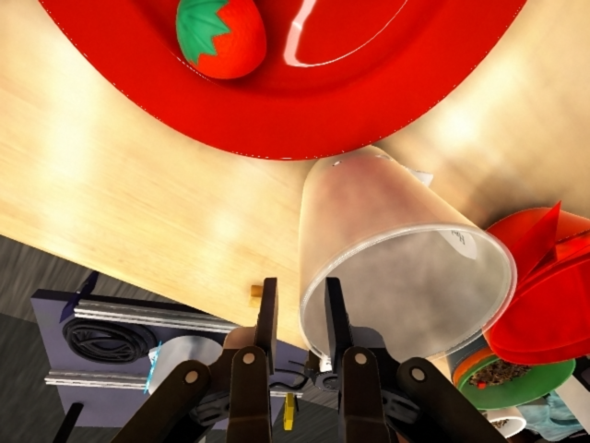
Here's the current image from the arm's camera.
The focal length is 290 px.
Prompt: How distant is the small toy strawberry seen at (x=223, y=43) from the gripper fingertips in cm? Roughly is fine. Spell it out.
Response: twelve centimetres

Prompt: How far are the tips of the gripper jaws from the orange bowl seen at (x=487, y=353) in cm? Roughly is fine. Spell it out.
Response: twenty-five centimetres

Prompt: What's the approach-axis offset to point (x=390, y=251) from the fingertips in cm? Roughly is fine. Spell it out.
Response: seven centimetres

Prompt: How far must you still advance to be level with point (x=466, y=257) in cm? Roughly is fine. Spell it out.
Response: two centimetres

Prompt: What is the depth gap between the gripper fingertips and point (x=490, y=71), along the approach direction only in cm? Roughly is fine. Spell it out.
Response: eleven centimetres

